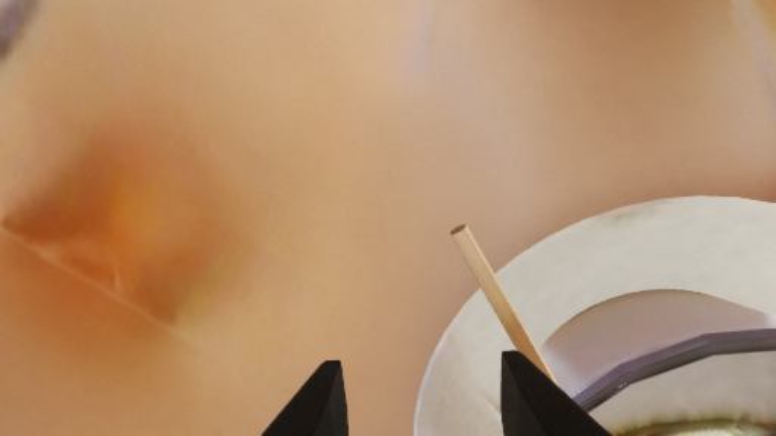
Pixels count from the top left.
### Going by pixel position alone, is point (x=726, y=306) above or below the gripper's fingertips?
above

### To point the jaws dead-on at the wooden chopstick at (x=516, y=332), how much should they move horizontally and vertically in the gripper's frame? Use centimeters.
right 2.3 centimeters / down 1.4 centimeters

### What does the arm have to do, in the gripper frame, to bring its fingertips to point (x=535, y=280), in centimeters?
right 4.1 centimeters / down 3.8 centimeters / forward 8.9 centimeters

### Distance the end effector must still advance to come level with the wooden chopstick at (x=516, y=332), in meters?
roughly 0.032 meters

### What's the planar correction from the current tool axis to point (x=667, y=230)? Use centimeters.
right 8.0 centimeters / down 2.0 centimeters

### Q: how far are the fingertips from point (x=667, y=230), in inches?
roughly 4.8 inches

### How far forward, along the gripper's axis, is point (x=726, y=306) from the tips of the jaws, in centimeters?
roughly 6.8 centimeters

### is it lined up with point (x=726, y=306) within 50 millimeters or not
no

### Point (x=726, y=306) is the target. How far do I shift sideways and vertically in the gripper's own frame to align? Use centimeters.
right 9.1 centimeters / down 3.2 centimeters

